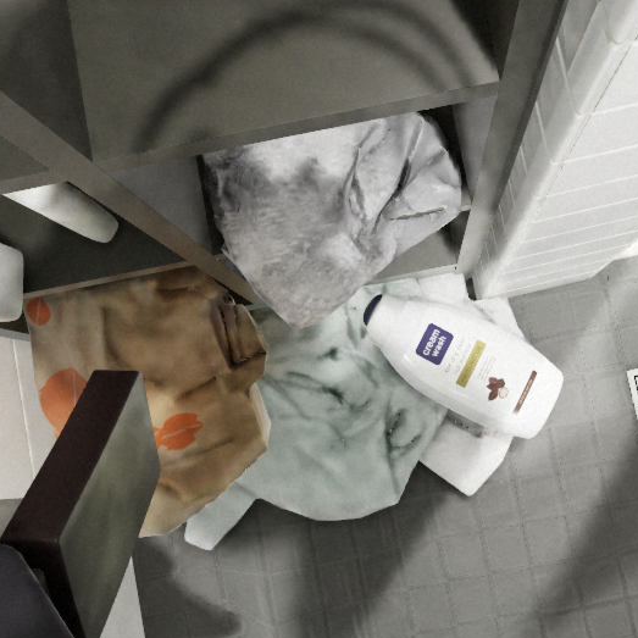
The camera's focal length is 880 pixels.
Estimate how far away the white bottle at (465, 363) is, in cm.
95.1
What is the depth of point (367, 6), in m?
0.417
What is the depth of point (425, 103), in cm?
42.2
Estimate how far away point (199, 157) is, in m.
0.655
